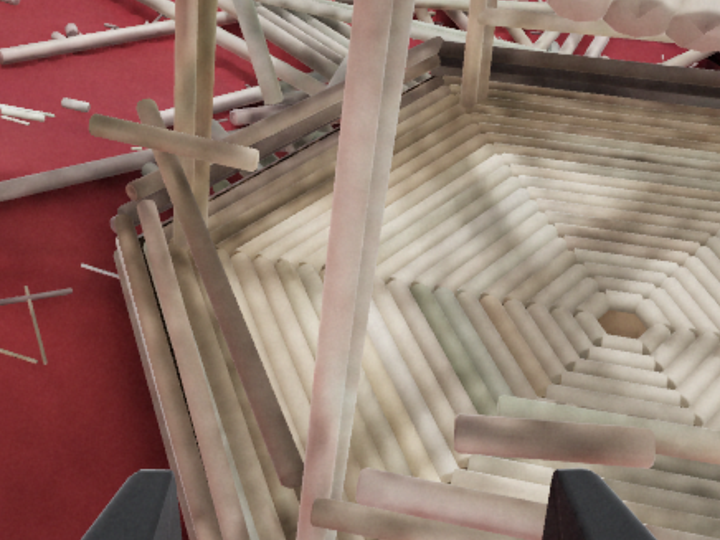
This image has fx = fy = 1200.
For the wooden stick at (301, 4) and point (631, 268), which is farther from the camera?
The wooden stick at (301, 4) is the more distant one.
How far is point (98, 461) beyond point (383, 124) as seen from the camera in cm?
Point (98, 461) sits 8.7 centimeters further back.
Say the depth of point (410, 398). I need it in cm.
Point (410, 398) sits about 24.4 centimeters away.
i need the depth for point (630, 17)
I need it in cm.
Maybe 9.8 centimeters.
